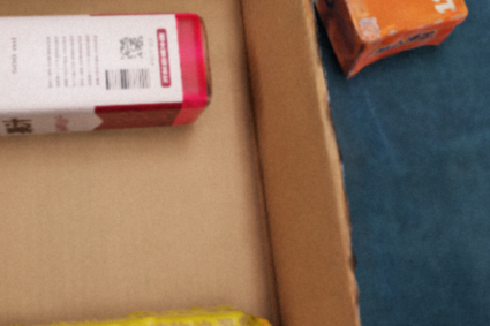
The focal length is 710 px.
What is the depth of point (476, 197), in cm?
51.0
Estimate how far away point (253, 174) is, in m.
0.483
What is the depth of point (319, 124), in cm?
38.3
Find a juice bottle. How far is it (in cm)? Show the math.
Position in the image: (57, 62)
Opposite edges: (66, 15), (72, 131)
Apparent size = √((72 − 66)² + (131 − 15)²) = 116 px
True size ≈ 7.5 cm
Depth = focal length × true size ÷ apparent size = 710 × 7.5 ÷ 116 = 45.9 cm
